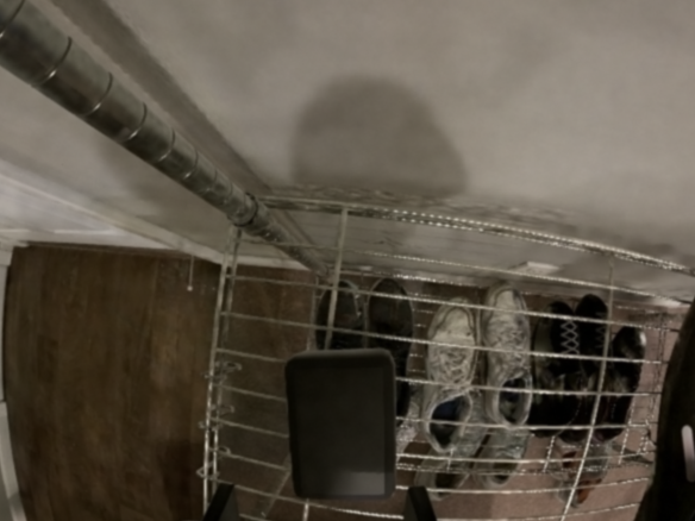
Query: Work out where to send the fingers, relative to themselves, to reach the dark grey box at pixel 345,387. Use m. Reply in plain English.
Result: Should be 0.013m right, 0.024m up and 0.073m forward.
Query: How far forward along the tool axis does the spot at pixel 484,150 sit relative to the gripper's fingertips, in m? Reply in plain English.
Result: 0.071m ahead.
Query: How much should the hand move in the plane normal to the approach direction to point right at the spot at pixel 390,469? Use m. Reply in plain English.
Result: The alignment correction needed for the spot at pixel 390,469 in the gripper frame is 0.043m right and 0.032m down.
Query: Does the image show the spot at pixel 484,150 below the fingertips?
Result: No.
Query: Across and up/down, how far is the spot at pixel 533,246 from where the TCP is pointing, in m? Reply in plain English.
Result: Move 0.273m right and 0.120m up to align with the spot at pixel 533,246.
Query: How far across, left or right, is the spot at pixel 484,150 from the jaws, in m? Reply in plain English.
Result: I'd say 0.102m right.
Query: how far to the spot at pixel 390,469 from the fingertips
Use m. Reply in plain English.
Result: The fingertips are 0.081m from the spot at pixel 390,469.
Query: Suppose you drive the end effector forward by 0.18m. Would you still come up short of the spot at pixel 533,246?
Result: Yes
